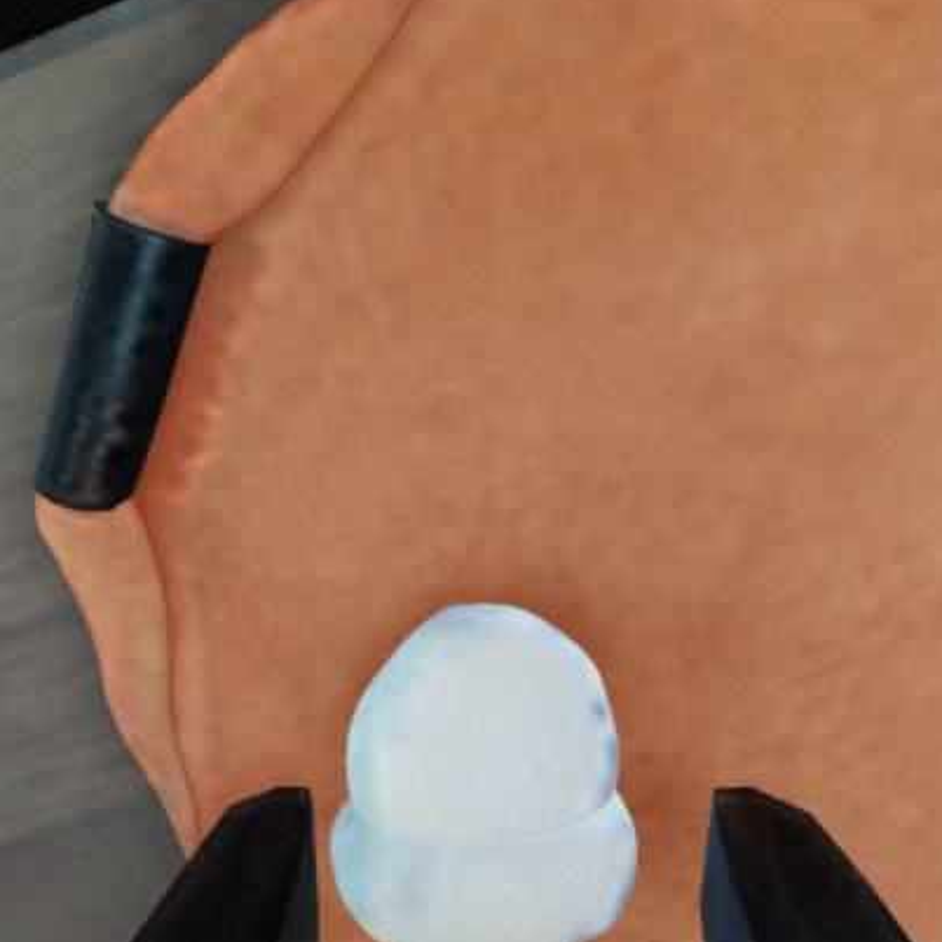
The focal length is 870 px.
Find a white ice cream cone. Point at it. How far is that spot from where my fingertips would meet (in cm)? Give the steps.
Where the fingertips would meet: at (509, 847), depth ≈ 12.2 cm
White ice cream cone: at (493, 704), depth ≈ 10.8 cm
Ahead = object depth - fingertip depth = 10.8 - 12.2 = -1.4 cm
Right of the fingertips ≈ -0.2 cm
Down from the fingertips ≈ -2.4 cm
Straight-line distance = √(ahead² + right² + down²) = √((-1.4)² + (-0.2)² + (-2.4)²) = 2.8 cm
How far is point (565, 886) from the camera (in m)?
0.11
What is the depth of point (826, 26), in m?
0.11
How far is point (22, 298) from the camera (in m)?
0.12
